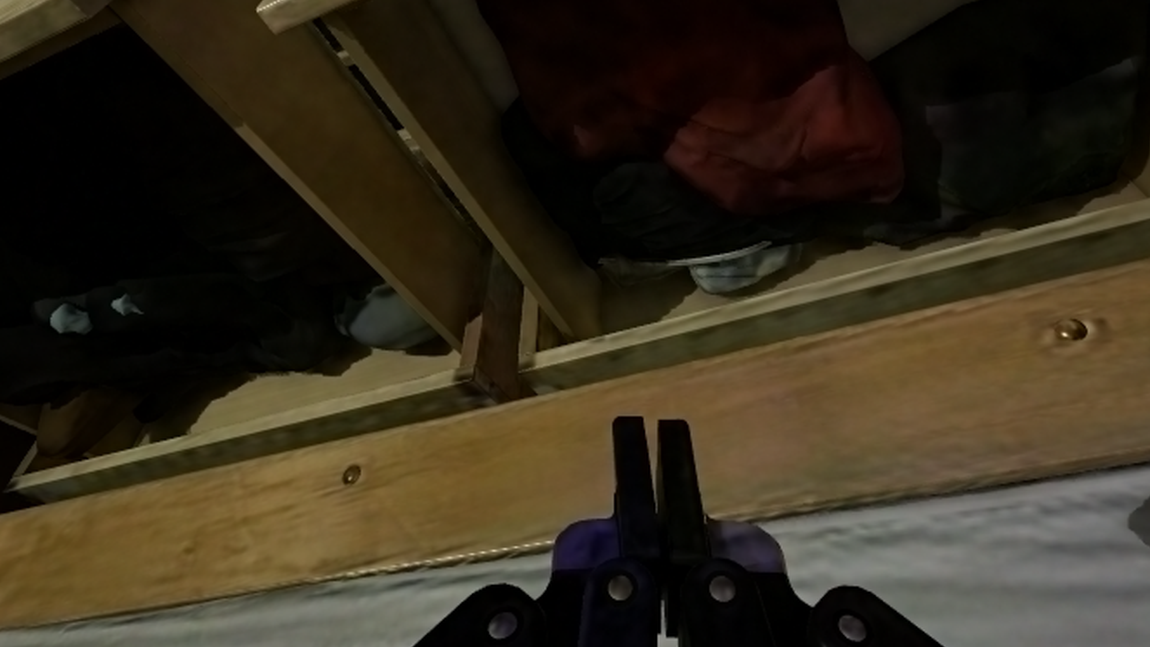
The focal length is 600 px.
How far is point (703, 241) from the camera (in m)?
0.602
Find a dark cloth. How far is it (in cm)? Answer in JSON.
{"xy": [989, 122], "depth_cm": 51.9}
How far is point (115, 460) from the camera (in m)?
0.692
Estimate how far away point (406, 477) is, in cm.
45.4
